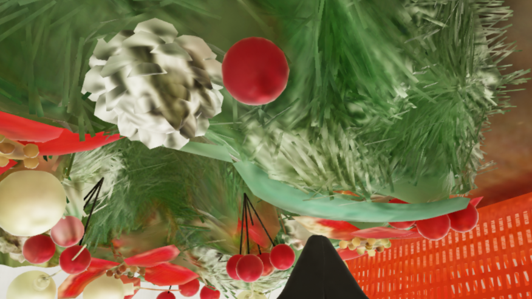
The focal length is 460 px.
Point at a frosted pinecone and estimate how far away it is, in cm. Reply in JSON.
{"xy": [132, 88], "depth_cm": 12.0}
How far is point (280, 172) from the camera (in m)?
0.14
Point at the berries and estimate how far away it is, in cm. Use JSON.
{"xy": [248, 263], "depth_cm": 22.8}
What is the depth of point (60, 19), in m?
0.12
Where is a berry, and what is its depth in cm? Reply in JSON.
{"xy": [264, 71], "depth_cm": 11.1}
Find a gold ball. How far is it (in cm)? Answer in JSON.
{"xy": [23, 194], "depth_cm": 15.3}
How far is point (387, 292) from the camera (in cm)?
44.6
